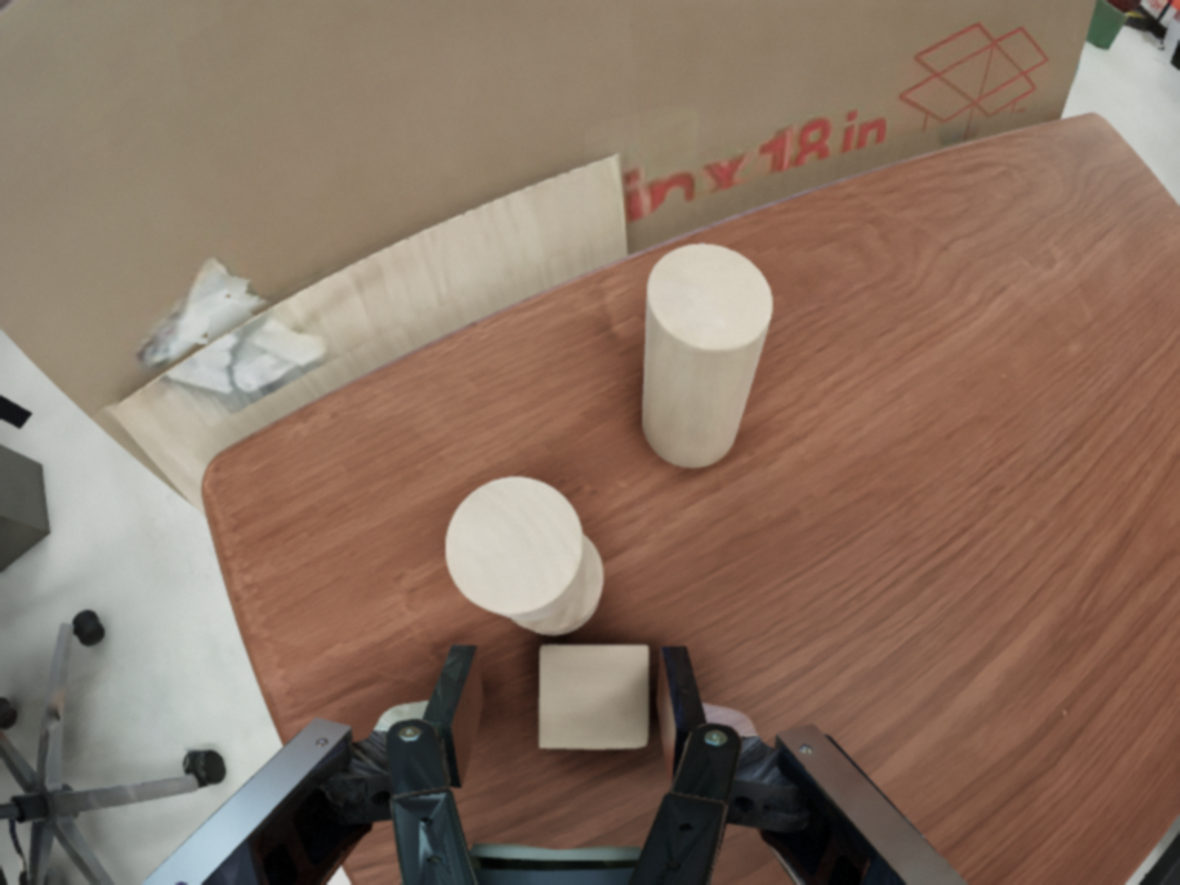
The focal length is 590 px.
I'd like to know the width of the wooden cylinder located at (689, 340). 0.029 metres
